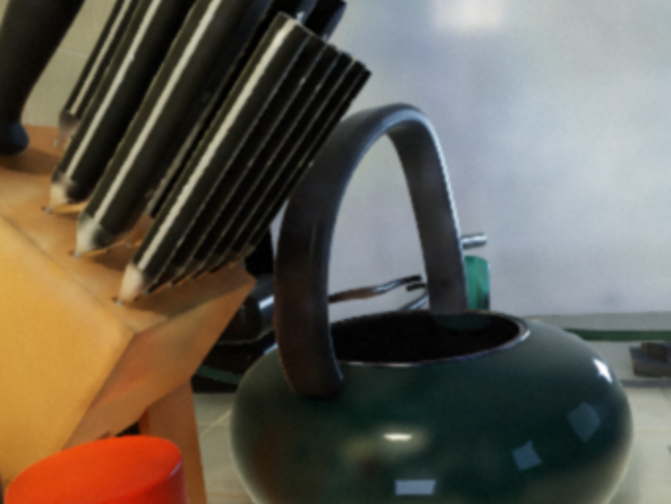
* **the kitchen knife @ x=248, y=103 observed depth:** 7.0 inches.
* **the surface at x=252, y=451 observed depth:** 11.6 inches.
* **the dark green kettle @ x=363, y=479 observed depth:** 10.2 inches.
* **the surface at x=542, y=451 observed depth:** 10.2 inches.
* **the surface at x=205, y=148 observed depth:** 7.2 inches.
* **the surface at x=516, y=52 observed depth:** 28.8 inches.
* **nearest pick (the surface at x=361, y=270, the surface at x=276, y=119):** The surface at x=276, y=119.
